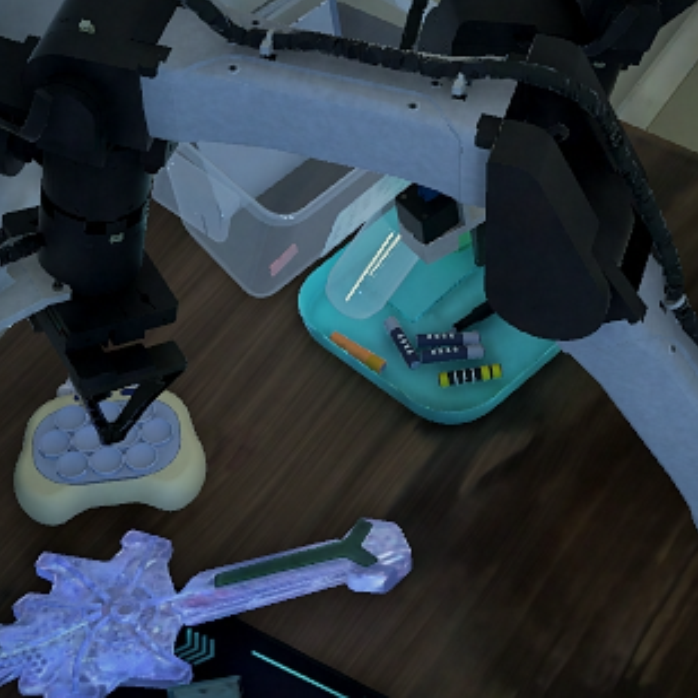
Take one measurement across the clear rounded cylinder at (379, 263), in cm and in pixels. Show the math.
Actual size ≈ 4.4 cm
Edges: (350, 241), (401, 280)
Size in the image = √((401 - 350)² + (280 - 241)²) = 64 px
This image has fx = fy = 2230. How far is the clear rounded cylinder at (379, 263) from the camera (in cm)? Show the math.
Distance = focal length · actual size / size in the image = 2230 · 4.4 / 64 = 153.3 cm
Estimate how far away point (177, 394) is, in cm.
150.6
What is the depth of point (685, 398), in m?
1.171
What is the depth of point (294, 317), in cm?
155.3
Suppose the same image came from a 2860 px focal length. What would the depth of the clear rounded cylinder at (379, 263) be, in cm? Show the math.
Distance = focal length · actual size / size in the image = 2860 · 4.4 / 64 = 196.6 cm
